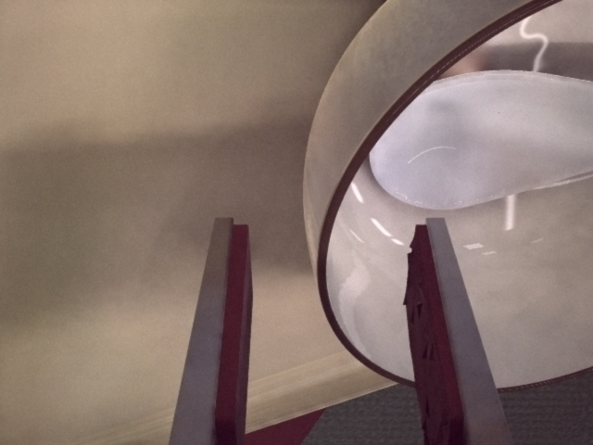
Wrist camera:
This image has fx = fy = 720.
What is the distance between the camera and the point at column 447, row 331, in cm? 11.7
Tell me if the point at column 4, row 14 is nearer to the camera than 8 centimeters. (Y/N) N
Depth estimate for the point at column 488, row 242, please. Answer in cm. 21.5
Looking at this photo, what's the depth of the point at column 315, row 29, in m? 0.182
